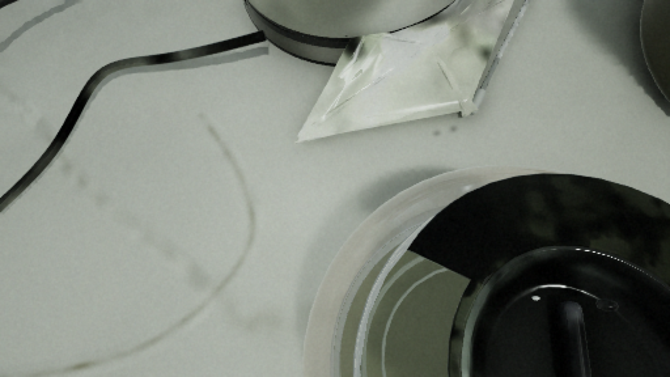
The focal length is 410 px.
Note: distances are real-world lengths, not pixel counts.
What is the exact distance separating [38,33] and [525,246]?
339mm

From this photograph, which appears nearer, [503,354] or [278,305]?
[503,354]

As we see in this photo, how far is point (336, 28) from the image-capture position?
0.690 feet

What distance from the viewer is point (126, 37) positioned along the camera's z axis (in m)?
0.272

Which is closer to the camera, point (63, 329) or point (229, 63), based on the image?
point (63, 329)

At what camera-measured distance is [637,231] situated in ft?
0.287

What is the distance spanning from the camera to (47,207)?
9.24 inches

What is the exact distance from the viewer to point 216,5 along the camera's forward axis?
269 millimetres

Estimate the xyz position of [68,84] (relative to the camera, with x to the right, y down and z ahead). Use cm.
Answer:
(-17.2, -6.7, 26.5)

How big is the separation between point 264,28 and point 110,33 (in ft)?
0.376

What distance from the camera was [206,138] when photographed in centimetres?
23.5

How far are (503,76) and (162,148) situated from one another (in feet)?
0.633

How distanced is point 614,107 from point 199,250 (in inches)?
8.67

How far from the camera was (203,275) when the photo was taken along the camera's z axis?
20.6 centimetres

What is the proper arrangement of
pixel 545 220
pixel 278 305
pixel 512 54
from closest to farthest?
pixel 545 220 < pixel 278 305 < pixel 512 54

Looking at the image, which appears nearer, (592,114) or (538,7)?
(592,114)

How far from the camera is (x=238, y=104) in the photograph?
0.239 m

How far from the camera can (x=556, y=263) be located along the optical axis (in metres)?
0.093

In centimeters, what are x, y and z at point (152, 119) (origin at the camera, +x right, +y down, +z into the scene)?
(-10.9, -4.1, 24.5)

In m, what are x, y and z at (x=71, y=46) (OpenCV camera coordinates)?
(-0.178, -0.096, 0.277)

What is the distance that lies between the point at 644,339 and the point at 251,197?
0.171 m

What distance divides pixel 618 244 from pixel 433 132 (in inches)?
5.28

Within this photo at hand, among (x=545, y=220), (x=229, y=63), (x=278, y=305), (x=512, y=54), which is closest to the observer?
(x=545, y=220)
